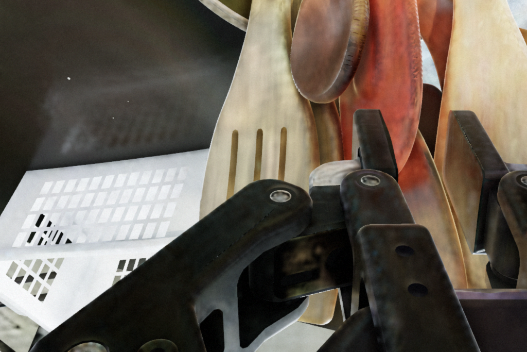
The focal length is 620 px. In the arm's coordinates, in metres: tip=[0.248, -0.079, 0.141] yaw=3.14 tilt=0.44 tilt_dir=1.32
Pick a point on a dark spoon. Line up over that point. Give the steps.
Dark spoon: at (329, 26)
Going straight down, the gripper lands at: (412, 32)
Error right in the image ~ -0.029 m
Error up in the image ~ -0.028 m
Image right, in the arm's axes = (cos(yaw), sin(yaw)) = (cos(3.14), sin(3.14)) = (-1.000, 0.002)
Image up, in the arm's axes = (-sin(yaw), cos(yaw)) = (-0.002, -1.000)
Move = error right * image right + error up * image up = -0.029 * (-1.000, 0.002) + (-0.028) * (-0.002, -1.000) = (0.029, 0.028) m
New position = tip + move = (0.248, -0.079) + (0.029, 0.028) = (0.277, -0.051) m
Length of the move = sqrt(0.029**2 + 0.028**2) = 0.040 m
Lined up before the move (within 0.02 m)? 0.040 >= 0.02, so no
